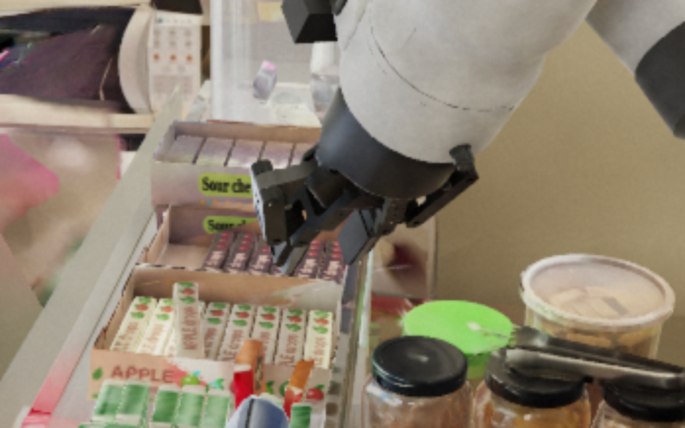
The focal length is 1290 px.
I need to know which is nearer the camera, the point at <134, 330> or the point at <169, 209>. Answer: The point at <134, 330>
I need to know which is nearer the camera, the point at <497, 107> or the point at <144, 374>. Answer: The point at <497, 107>
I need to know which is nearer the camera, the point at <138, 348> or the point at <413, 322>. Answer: The point at <138, 348>
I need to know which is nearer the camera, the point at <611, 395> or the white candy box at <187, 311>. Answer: The white candy box at <187, 311>
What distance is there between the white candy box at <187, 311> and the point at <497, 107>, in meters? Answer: 0.349 meters
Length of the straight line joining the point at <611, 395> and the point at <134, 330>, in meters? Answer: 0.589 meters
